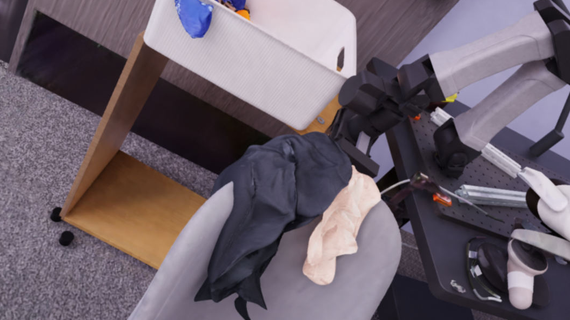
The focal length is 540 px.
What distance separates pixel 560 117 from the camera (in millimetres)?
1355

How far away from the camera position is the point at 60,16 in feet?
4.93

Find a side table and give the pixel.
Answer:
(106, 192)

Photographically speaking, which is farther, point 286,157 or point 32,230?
point 32,230

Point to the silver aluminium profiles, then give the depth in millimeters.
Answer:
(504, 196), 1077 millimeters

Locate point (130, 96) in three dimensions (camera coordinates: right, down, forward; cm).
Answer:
(-36.2, -14.9, 126.8)

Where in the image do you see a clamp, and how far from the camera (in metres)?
(395, 206), 0.985 metres

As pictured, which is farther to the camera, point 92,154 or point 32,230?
point 32,230

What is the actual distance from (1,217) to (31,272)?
0.17 meters

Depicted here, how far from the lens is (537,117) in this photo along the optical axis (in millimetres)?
1792

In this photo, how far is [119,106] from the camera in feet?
3.95

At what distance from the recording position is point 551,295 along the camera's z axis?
100.5cm

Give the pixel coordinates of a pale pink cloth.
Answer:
[364, 192]

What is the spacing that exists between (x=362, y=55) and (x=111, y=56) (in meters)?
0.72

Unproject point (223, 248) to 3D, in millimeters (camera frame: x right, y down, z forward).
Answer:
(-80, 117, 706)

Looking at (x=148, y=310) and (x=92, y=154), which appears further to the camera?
(x=92, y=154)

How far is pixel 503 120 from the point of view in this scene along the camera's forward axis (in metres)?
0.96

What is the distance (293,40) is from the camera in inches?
49.40

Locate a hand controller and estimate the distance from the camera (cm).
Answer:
(521, 244), 88.2 cm

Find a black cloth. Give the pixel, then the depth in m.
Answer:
(292, 189), 0.707 m

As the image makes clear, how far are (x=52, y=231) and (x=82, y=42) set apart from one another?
0.54 m

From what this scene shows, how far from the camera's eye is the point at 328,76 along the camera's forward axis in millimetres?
985

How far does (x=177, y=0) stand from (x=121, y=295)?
83.9 cm
